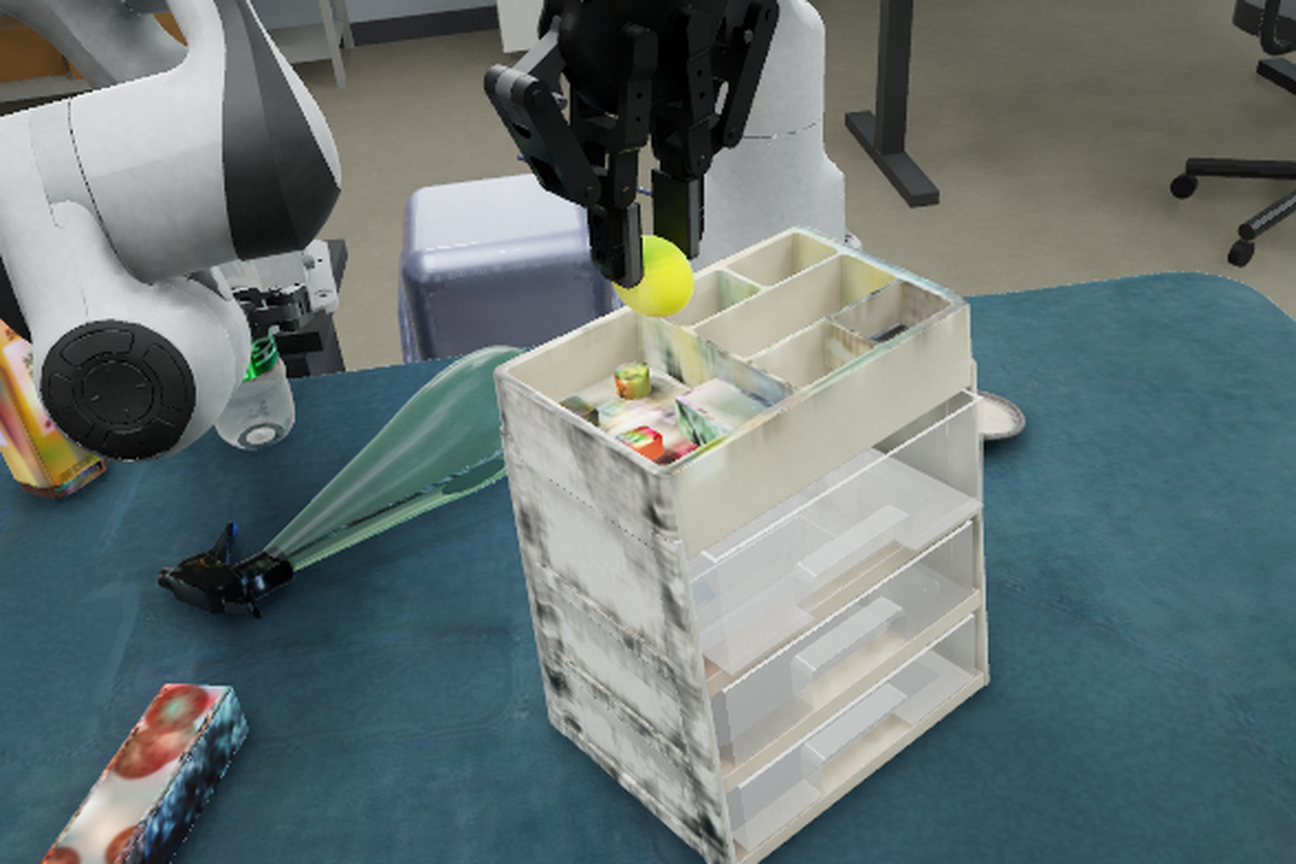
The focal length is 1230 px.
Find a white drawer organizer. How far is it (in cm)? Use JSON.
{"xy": [667, 662], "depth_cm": 57.7}
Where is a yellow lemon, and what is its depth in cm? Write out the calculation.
Position in the image: (672, 280)
Opposite edges: (637, 311), (679, 248)
Apparent span = sqrt((679 - 637)^2 + (311 - 248)^2) = 76 px
True span ≈ 3.2 cm
Depth = focal length * true span / apparent span = 1230 * 3.2 / 76 = 51.8 cm
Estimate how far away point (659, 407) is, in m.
0.606
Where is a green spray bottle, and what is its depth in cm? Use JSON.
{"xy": [430, 432], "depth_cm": 87.5}
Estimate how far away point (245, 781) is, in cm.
72.1
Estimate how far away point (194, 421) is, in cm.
60.3
